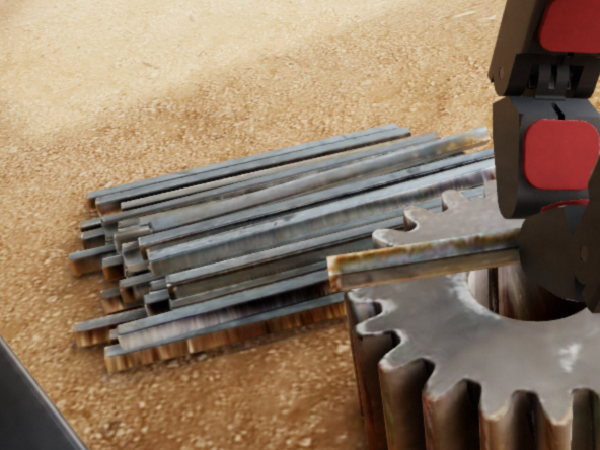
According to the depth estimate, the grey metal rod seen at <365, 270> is 0.361 metres from the camera.
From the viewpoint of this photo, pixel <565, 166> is 0.351 metres away.
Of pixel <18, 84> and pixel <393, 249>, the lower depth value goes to pixel <393, 249>.
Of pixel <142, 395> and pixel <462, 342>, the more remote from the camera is pixel <142, 395>.
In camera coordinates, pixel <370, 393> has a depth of 0.400 metres.
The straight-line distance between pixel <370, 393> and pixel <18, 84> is 0.657 metres.
